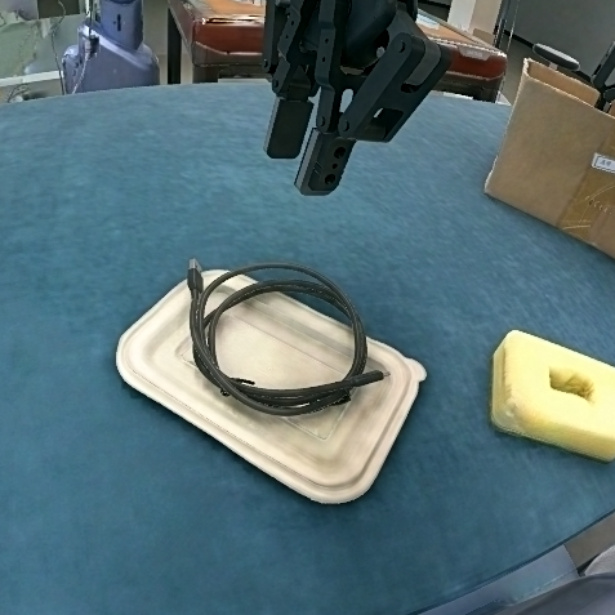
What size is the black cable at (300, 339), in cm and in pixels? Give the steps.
Real size ≈ 11.4 cm
Edge pixels: (190, 336), (365, 341)
Size in pixels = √((365 - 190)² + (341 - 336)²) = 175 px
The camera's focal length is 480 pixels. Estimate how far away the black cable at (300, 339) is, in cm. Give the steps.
Distance = focal length × real size / size in pixels = 480 × 11.4 / 175 = 31.3 cm
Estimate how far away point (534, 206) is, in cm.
47.6
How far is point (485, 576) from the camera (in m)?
0.22
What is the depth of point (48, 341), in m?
0.32
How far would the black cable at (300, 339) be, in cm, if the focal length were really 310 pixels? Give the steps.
Distance = focal length × real size / size in pixels = 310 × 11.4 / 175 = 20.2 cm
